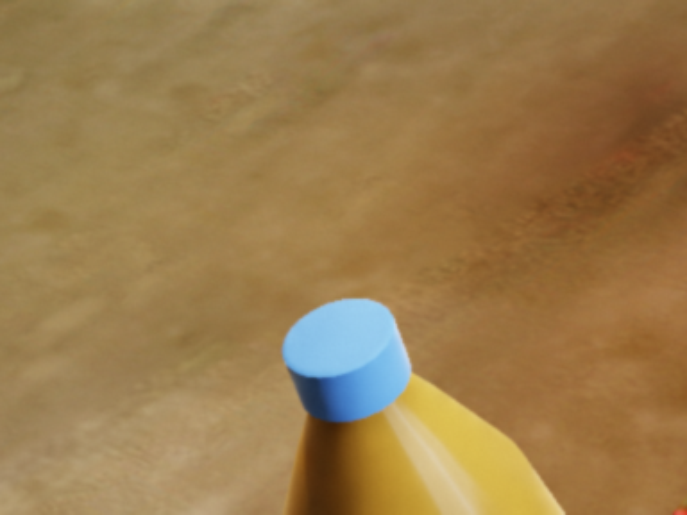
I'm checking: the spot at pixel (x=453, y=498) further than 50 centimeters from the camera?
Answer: yes
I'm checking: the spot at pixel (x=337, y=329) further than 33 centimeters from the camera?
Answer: yes
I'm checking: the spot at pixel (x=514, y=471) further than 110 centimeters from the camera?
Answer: no
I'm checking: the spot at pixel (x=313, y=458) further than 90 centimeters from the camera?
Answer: no
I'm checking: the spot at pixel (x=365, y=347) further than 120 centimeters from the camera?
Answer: no
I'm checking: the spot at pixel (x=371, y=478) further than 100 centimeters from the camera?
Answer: no
